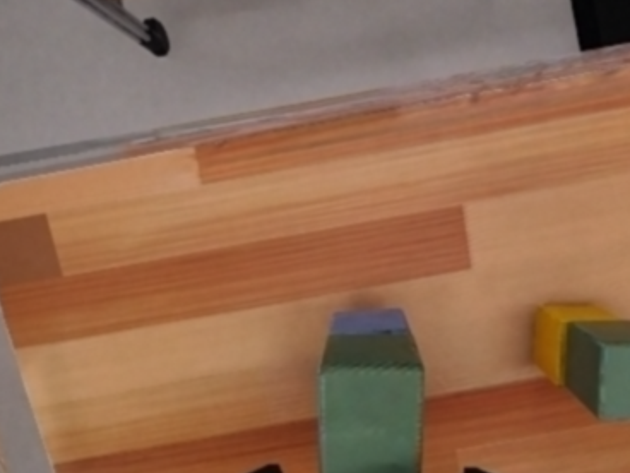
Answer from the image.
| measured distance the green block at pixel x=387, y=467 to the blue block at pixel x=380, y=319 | 5.2 cm |
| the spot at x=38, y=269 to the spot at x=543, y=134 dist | 24.3 cm |
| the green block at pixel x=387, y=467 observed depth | 12.3 cm |
